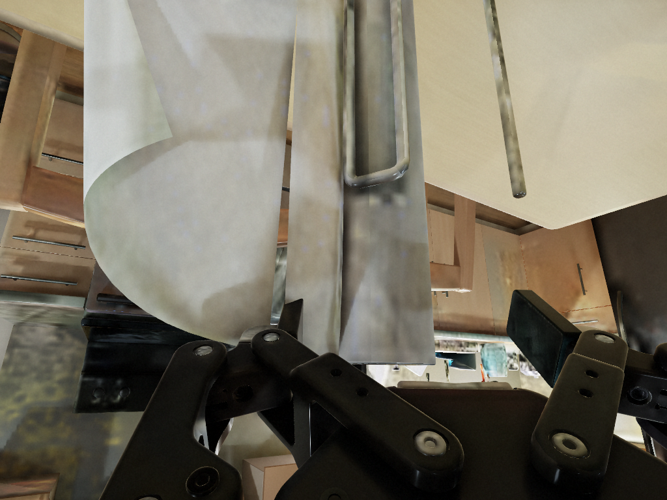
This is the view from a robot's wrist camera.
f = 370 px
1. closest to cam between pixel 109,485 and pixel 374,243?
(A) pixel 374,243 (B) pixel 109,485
(B)
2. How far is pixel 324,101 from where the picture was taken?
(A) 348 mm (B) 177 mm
(B)
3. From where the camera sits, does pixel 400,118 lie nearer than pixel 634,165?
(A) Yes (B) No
(A)
